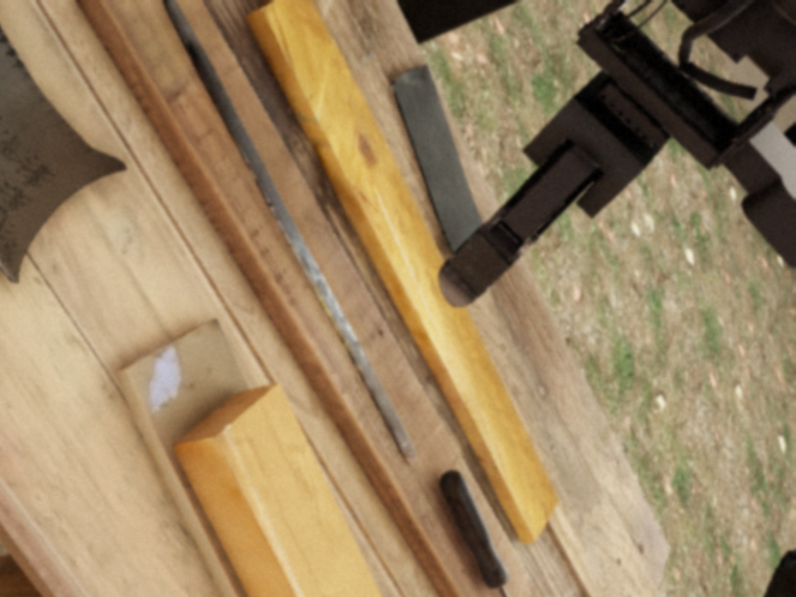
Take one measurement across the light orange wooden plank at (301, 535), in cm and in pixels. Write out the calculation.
Actual size ≈ 6.9 cm
Edges: (235, 569), (342, 516)
Size in pixels = √((342 − 235)² + (569 − 516)²) = 119 px
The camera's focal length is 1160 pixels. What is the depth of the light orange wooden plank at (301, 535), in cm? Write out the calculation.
Distance = focal length × actual size ÷ size in pixels = 1160 × 6.9 ÷ 119 = 67.3 cm
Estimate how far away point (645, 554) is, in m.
1.06
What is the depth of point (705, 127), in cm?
62.9
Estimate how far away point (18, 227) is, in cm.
56.8
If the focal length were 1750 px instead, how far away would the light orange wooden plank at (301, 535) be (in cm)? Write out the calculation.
Distance = focal length × actual size ÷ size in pixels = 1750 × 6.9 ÷ 119 = 101.5 cm
